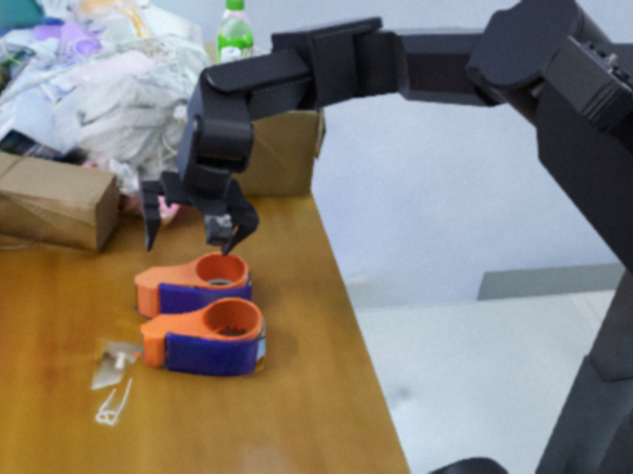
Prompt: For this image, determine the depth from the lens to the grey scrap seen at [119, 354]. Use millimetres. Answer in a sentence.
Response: The camera is separated from the grey scrap seen at [119, 354] by 1040 millimetres.

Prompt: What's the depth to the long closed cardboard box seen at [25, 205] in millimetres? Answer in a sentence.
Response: Measured from the camera, the long closed cardboard box seen at [25, 205] is 1142 millimetres away.

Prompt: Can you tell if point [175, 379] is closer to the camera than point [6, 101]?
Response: Yes

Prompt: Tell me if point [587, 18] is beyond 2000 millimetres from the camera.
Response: No

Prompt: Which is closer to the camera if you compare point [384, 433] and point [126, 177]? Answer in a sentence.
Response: Between point [384, 433] and point [126, 177], the one more in the foreground is point [384, 433].

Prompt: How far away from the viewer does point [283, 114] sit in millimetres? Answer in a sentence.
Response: The range from the camera to point [283, 114] is 1269 millimetres.

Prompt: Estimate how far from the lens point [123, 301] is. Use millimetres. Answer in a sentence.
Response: Measured from the camera, point [123, 301] is 1121 millimetres away.

